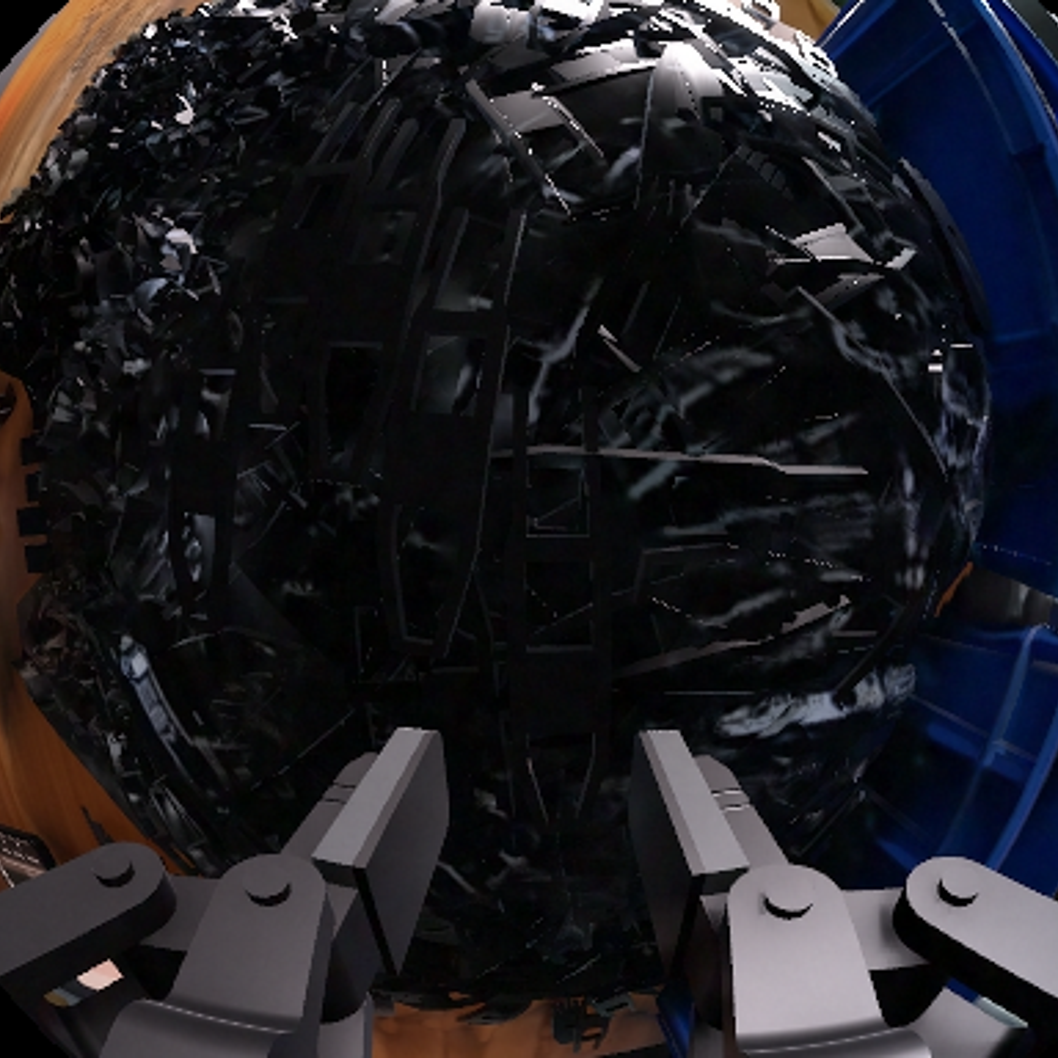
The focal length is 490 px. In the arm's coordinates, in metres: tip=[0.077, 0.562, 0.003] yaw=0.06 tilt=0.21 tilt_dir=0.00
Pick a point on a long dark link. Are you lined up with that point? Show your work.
Long dark link: at (563, 673)
Going straight down, the gripper lands at: (511, 717)
Error right in the image ≈ 0.011 m
Error up in the image ≈ 0.010 m
Image right, in the arm's axes = (cos(yaw), sin(yaw)) = (cos(0.06), sin(0.06)) = (0.998, 0.060)
Image up, in the arm's axes = (-sin(yaw), cos(yaw)) = (-0.060, 0.998)
Move = error right × image right + error up × image up = 0.011 × (0.998, 0.060) + 0.010 × (-0.060, 0.998) = (0.010, 0.011) m
Target = tip + move = (0.077, 0.562) + (0.010, 0.011) = (0.087, 0.573) m
Distance to move = √(0.010² + 0.011²) = 0.015 m
Lined up (within 0.02 m)? 0.015 < 0.02, so yes
